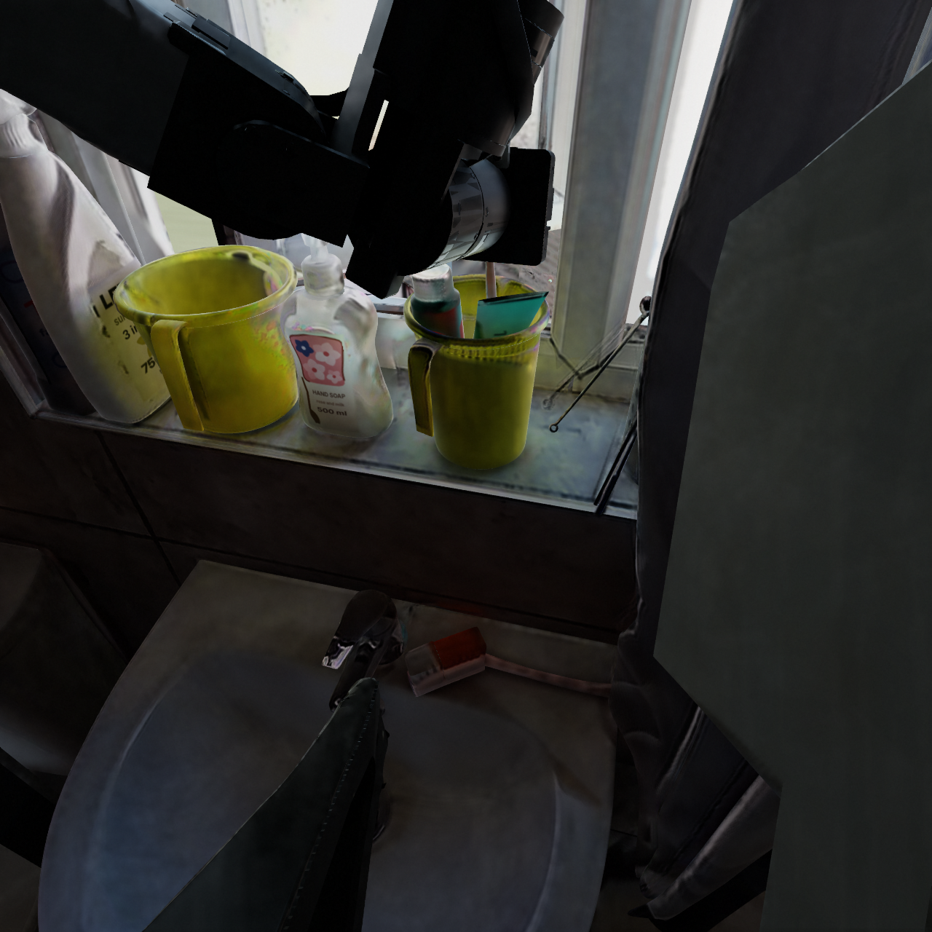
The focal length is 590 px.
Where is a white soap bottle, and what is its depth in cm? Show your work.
Position in the image: (352, 388)
Edge pixels: (295, 368), (377, 355)
Size in pixels = √((377 − 295)² + (368 − 355)²) = 83 px
True size ≈ 7.0 cm
Depth = focal length × true size / size in pixels = 590 × 7.0 / 83 = 49.8 cm
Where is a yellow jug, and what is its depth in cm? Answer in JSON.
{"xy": [219, 365], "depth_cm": 49.2}
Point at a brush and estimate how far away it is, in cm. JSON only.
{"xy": [436, 667], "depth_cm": 53.7}
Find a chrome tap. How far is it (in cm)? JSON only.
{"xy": [381, 628], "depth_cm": 53.7}
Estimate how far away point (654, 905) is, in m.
0.465
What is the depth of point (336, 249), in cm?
69.4
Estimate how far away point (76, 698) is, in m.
0.785
